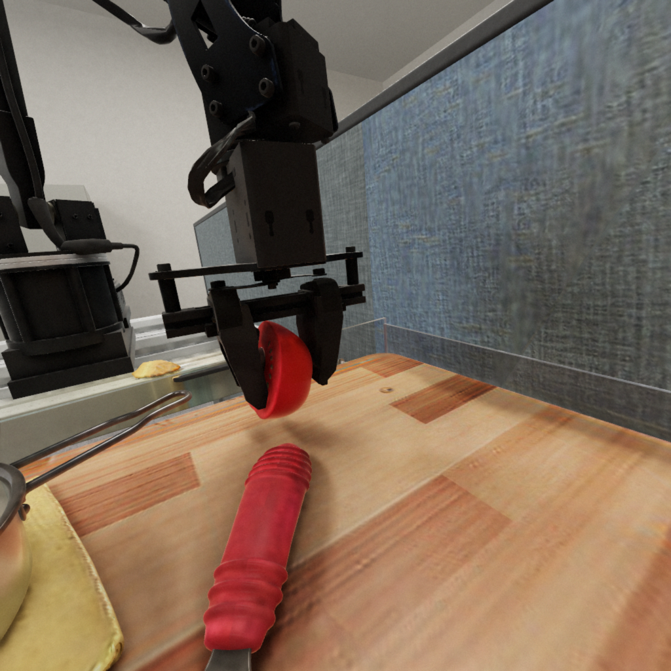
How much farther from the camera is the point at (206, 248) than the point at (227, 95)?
The point at (206, 248) is farther by 1.011 m.
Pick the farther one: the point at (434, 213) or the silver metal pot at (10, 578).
the point at (434, 213)
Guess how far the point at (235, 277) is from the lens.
Around 0.895 m.
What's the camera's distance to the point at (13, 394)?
Its depth is about 0.273 m.
